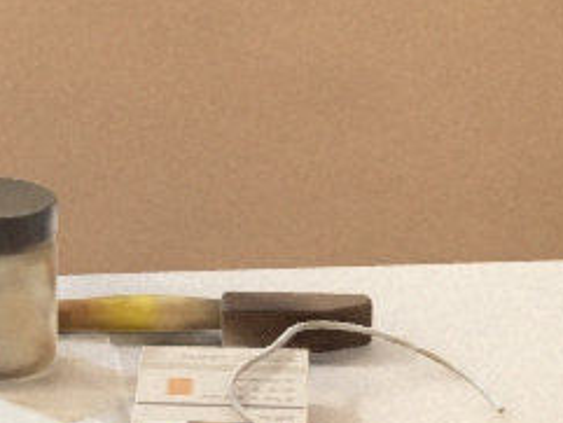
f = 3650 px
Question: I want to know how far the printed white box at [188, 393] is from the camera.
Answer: 1.69 m

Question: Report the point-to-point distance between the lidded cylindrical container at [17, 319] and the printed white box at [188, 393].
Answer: 0.12 m

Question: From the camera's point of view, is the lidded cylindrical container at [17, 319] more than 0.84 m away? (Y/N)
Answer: Y

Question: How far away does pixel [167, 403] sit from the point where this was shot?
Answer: 1.67 m

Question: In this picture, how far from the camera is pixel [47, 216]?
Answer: 1.75 m

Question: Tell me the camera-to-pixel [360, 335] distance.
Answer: 1.82 m

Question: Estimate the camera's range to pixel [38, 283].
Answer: 1.76 m

